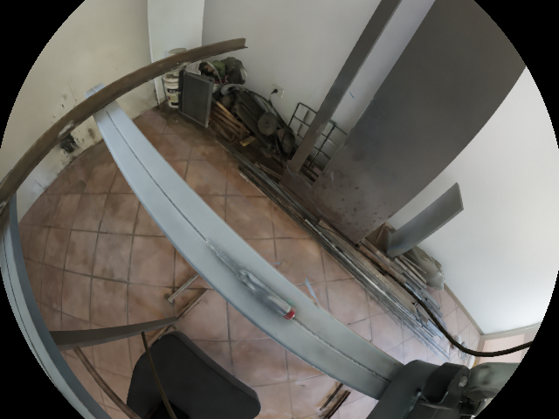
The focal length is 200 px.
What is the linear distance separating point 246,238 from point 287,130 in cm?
86.8

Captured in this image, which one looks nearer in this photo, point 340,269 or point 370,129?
point 370,129

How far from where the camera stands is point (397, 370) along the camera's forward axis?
177 millimetres

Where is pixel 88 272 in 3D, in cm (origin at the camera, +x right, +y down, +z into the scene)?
(-124.3, 41.2, 80.3)

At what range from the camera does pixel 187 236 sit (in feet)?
0.685

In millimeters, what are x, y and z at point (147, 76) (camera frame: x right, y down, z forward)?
(-331, -333, 334)

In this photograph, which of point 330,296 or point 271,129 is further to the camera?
point 271,129

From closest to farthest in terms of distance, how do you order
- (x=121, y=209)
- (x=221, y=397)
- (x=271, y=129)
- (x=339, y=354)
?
1. (x=339, y=354)
2. (x=221, y=397)
3. (x=121, y=209)
4. (x=271, y=129)

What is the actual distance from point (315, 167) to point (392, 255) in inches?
37.27

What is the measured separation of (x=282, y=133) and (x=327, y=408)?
6.576 feet

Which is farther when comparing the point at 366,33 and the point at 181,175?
the point at 181,175

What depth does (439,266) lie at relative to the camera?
3.973ft

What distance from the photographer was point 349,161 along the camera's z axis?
1.023m

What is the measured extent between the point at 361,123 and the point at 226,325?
128.3 centimetres

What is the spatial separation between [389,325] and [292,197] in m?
1.198

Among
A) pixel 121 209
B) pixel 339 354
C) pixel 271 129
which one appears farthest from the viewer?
pixel 271 129

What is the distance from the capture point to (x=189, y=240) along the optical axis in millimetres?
208

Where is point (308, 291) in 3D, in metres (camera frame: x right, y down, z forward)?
(0.179, 0.504, 1.123)

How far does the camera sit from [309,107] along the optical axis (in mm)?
1233

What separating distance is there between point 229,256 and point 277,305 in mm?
75

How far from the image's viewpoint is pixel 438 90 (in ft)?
1.808

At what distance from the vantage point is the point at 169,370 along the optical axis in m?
0.555

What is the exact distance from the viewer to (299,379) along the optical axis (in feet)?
2.792
